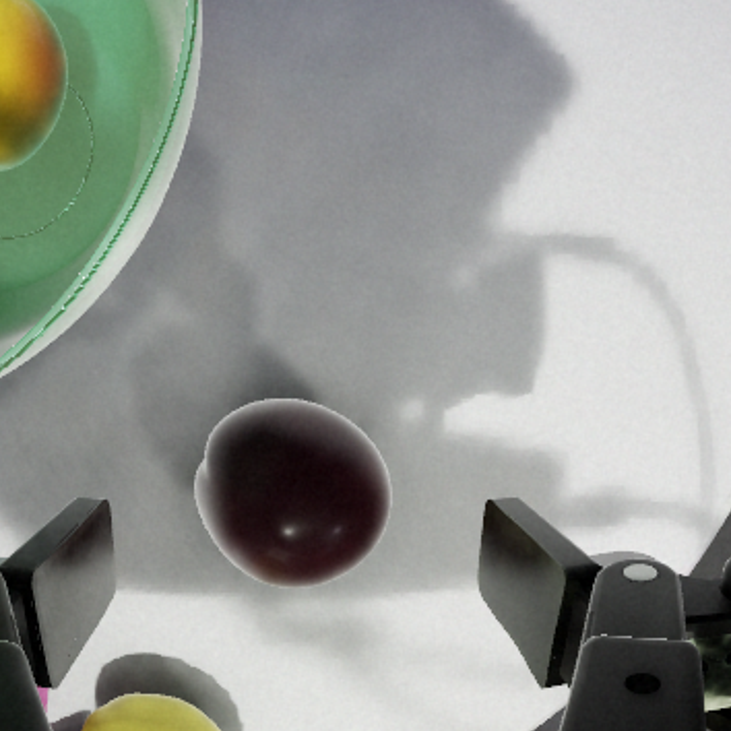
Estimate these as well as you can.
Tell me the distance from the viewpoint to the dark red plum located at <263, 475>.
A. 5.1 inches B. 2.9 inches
A. 5.1 inches
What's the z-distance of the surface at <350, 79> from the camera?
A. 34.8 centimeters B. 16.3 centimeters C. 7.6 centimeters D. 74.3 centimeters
B. 16.3 centimeters
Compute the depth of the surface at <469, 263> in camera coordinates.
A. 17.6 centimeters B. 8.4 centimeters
A. 17.6 centimeters
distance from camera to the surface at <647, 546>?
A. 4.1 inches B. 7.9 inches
B. 7.9 inches
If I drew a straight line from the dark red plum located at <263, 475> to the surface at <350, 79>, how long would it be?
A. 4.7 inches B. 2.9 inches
A. 4.7 inches
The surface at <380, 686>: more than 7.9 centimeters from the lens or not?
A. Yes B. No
A. Yes
